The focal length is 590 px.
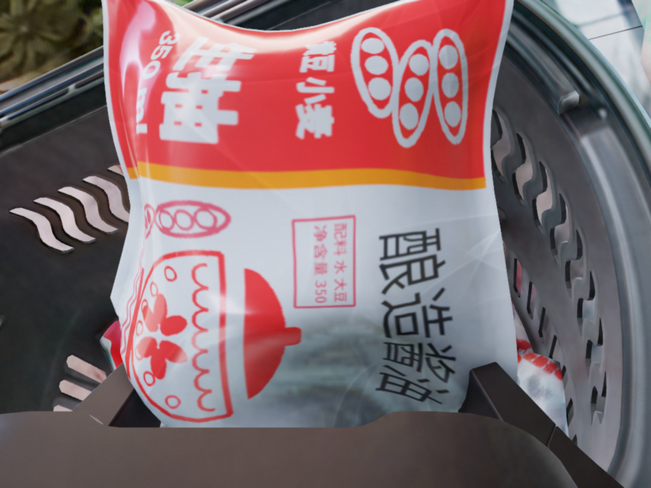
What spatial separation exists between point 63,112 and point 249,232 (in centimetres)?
32.5

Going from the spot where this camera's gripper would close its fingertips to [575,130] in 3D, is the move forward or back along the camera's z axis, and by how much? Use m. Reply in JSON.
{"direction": "forward", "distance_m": 0.117}

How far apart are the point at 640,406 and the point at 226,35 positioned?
0.603 feet

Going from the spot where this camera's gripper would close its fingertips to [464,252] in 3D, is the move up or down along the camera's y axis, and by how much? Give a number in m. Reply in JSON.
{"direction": "up", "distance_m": 0.026}

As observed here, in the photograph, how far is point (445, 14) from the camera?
0.13 meters

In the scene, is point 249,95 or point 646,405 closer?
point 249,95

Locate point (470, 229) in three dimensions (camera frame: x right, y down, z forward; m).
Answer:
(0.034, -0.004, 0.138)

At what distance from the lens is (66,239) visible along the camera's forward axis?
484mm

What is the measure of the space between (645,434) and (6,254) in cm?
46.2

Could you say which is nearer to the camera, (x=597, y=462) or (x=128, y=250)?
(x=128, y=250)

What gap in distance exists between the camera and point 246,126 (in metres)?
0.12

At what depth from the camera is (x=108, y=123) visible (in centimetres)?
40.6

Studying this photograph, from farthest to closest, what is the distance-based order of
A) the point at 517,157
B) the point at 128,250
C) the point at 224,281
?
1. the point at 517,157
2. the point at 128,250
3. the point at 224,281

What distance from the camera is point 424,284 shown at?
126 millimetres

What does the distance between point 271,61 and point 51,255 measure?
17.13 inches

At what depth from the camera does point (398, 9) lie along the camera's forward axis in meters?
0.14

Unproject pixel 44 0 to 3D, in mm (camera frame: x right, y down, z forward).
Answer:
(-226, -197, 476)

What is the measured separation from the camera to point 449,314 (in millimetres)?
130

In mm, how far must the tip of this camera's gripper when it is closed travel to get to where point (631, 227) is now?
160

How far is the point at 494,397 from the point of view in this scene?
12.4 cm

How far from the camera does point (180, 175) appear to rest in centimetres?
12.0

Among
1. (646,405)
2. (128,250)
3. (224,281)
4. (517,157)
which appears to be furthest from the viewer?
(517,157)

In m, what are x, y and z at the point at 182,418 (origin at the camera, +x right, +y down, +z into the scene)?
(-0.031, 0.038, 0.127)

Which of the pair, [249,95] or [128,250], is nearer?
[249,95]

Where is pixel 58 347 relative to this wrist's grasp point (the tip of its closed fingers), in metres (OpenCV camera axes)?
(-0.234, 0.066, 0.379)

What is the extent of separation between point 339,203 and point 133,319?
0.171 ft

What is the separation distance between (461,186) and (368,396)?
56 mm
